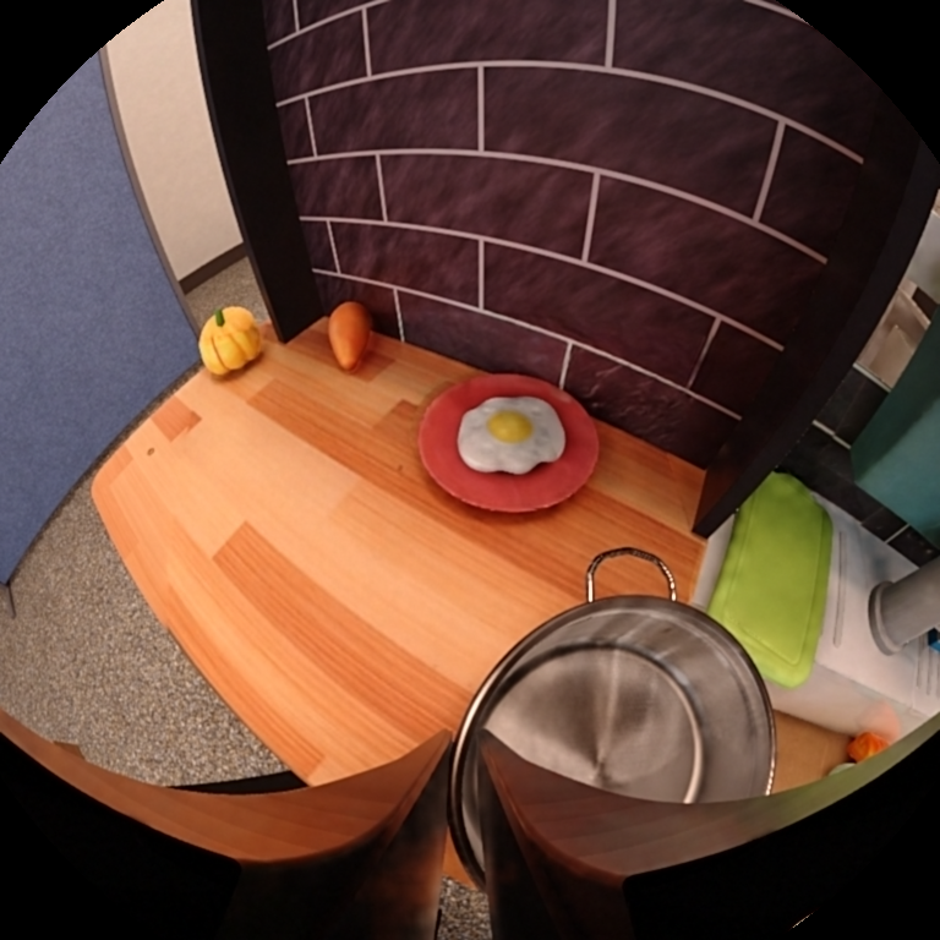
**Question:** Say the move that gets the fingers lined up with the orange carrot at (345,338). (Unit: centimetres)
**Answer:** Left 8.4 centimeters and up 12.0 centimeters

**Question:** If the hand keeps moving straight where it points, how far until the fingertips are level with the orange carrot at (345,338) in centimetres?
**Answer:** 19.5 centimeters

